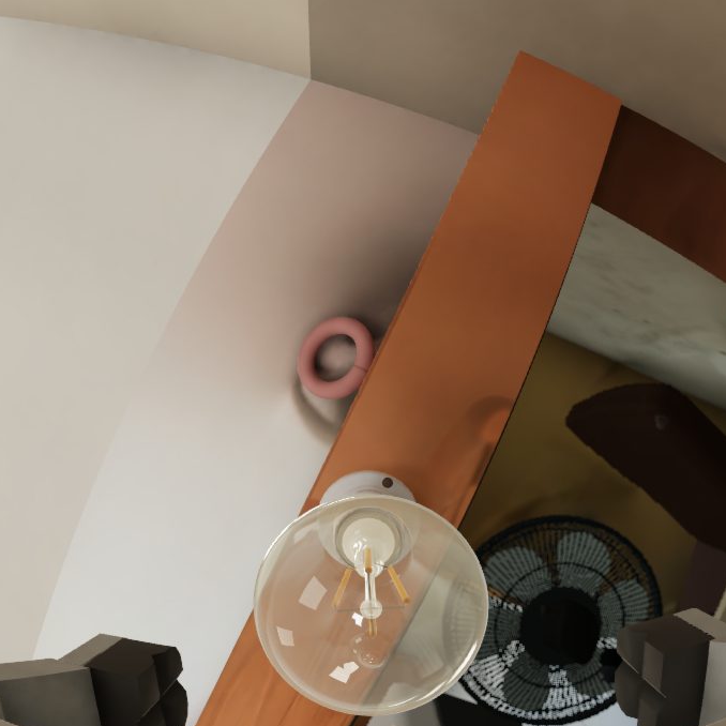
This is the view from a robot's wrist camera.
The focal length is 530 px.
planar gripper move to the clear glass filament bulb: Left: 0.2 inches, up: 0.2 inches.
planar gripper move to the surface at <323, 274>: Left: 2.0 inches, up: 6.3 inches.
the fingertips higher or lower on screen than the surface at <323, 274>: Lower.
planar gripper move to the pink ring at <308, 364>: Left: 2.3 inches, up: 3.5 inches.
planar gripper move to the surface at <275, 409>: Left: 3.3 inches, up: 2.3 inches.
